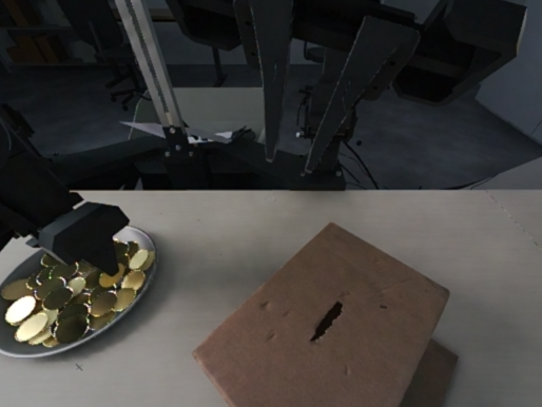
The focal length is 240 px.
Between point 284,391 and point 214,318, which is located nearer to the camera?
point 284,391

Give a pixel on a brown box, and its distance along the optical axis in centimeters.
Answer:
(310,346), 18.1 centimeters

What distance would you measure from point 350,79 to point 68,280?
0.437 m

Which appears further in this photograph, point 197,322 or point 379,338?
point 197,322

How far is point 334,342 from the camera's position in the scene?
7.18 inches

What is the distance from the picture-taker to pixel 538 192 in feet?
1.515

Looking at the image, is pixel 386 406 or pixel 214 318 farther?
pixel 214 318

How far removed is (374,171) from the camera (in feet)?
6.027

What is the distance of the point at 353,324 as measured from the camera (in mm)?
192

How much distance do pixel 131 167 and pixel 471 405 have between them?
794 millimetres

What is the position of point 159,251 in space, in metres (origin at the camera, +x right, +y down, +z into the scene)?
(-0.174, 0.078, 0.393)

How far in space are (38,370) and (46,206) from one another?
189 mm

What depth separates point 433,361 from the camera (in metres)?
0.249

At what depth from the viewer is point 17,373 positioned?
0.272 metres

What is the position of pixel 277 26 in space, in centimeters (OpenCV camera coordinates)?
(0.4, -8.6, 12.7)

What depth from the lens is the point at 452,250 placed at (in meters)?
0.368

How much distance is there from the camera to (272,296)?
0.214 metres

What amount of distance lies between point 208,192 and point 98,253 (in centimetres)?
23.9
